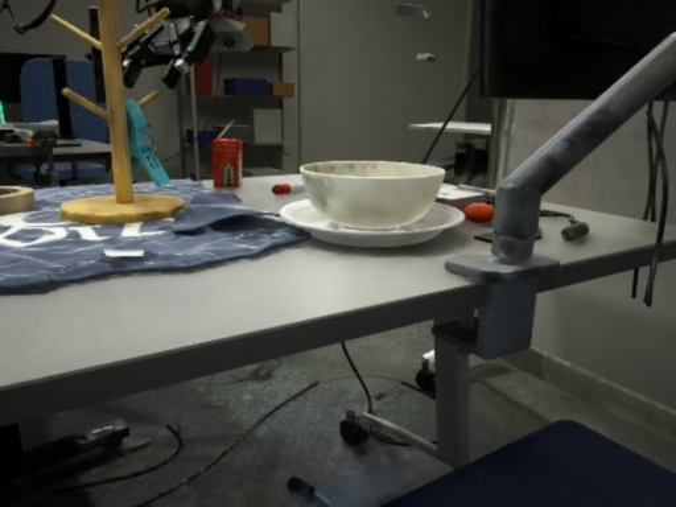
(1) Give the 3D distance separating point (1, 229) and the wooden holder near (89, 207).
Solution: 0.104 metres
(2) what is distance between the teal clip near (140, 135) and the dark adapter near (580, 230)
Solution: 0.587 metres
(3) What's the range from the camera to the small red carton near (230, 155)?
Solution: 0.995 metres
